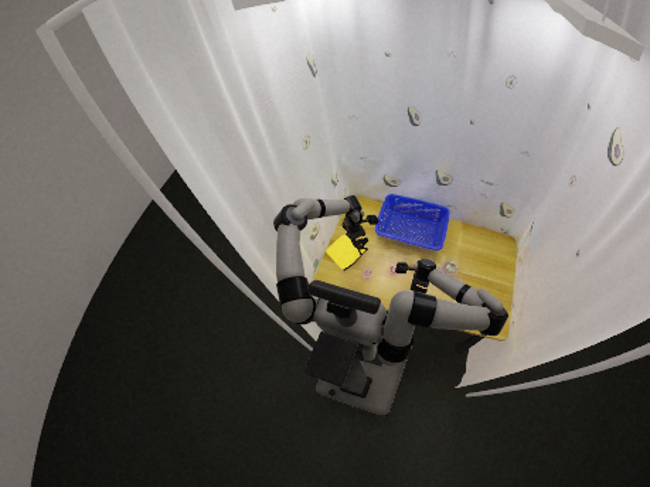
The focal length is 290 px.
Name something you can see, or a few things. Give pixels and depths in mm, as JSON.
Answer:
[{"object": "blue plastic basket", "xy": [436, 227], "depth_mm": 1417}, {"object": "yellow cloth", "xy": [339, 251], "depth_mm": 1436}]

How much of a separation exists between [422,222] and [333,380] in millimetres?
1009

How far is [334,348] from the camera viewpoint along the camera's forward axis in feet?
2.427

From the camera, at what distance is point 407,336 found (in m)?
0.722

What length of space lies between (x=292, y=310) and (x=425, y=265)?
0.456 meters

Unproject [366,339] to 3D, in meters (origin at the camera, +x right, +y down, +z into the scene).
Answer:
(0.110, 0.261, 0.758)

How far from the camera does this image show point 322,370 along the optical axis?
0.715 metres

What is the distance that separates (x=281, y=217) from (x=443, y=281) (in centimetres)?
53.2

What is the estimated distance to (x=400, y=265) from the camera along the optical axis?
3.624ft

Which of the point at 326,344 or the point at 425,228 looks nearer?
the point at 326,344

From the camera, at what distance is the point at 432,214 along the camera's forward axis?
1.412 meters

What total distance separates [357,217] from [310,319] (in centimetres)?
41.9

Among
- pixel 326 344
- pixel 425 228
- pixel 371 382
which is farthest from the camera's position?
pixel 371 382

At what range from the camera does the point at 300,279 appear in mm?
750

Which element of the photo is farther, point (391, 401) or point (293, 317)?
point (391, 401)

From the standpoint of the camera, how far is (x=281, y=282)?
29.39 inches

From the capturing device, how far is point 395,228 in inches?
57.57

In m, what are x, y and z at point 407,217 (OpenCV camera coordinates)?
(0.432, -0.138, 1.483)
